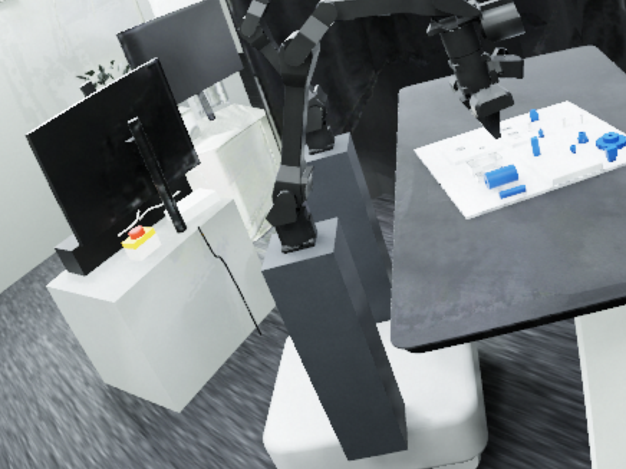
Q: Where along the depth axis is the point at (x=336, y=142), counting from the camera? Answer in m. Reply in plain English.
A: The camera's distance to the point at (x=336, y=142) comes out to 1.7 m.
Q: Estimate the camera's range to the point at (x=547, y=366). Answer in m. Reply in plain English.
A: The camera depth at the point at (x=547, y=366) is 1.8 m.
Q: Given the point at (x=369, y=36) and the point at (x=85, y=161), return the one farther from the camera. Reply in plain English.
A: Out of the point at (x=369, y=36) and the point at (x=85, y=161), the one further from the camera is the point at (x=369, y=36).
Q: What is the depth value of the point at (x=353, y=316)? Answer in m. Reply in plain English.
A: From where the picture was taken, the point at (x=353, y=316) is about 1.2 m away.
Q: How far is the point at (x=332, y=106) from me, looking through this camera? Answer in m. Reply in plain English.
A: The distance from the camera to the point at (x=332, y=106) is 2.9 m.
Q: In this picture, how far from the camera is the point at (x=576, y=357)? Answer in m. Reply in plain English.
A: The image puts the point at (x=576, y=357) at a depth of 1.8 m.
Q: Estimate the real-world distance between the point at (x=85, y=161) and the point at (x=547, y=366). Answer in m. Reply in plain English.
A: Taking depth into account, the point at (x=85, y=161) and the point at (x=547, y=366) are 1.6 m apart.
